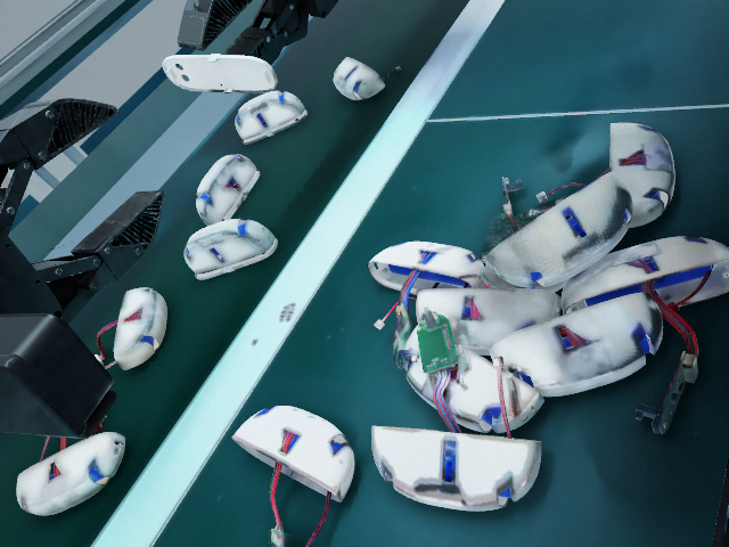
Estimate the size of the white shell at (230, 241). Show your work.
True size ≈ 9.1 cm
Edge pixels: (184, 257), (268, 229)
Apparent size = √((268 - 184)² + (257 - 229)²) = 89 px
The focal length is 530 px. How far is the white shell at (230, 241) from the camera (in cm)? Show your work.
Distance from the camera = focal length · true size / apparent size = 530 · 9.1 / 89 = 54.2 cm
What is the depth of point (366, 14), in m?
0.83
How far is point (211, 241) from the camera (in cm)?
51.2
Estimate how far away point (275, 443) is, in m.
0.34
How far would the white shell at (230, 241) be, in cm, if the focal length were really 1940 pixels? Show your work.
Distance from the camera = focal length · true size / apparent size = 1940 · 9.1 / 89 = 198.4 cm
